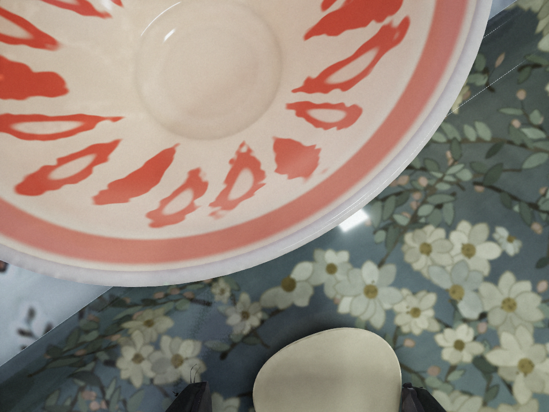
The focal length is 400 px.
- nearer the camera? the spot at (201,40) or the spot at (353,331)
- The spot at (353,331) is nearer.
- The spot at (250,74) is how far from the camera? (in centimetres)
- About 12.5 centimeters from the camera.
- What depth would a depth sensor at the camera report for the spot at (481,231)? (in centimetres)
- Around 11.5 centimeters.
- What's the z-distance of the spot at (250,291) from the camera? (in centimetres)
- Depth: 11.8 centimeters.
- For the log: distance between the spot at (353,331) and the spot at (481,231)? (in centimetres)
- Just about 4.9 centimeters.
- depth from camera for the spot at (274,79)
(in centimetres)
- The depth is 12.2 centimeters.
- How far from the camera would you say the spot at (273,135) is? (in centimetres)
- Estimated at 10.6 centimeters.
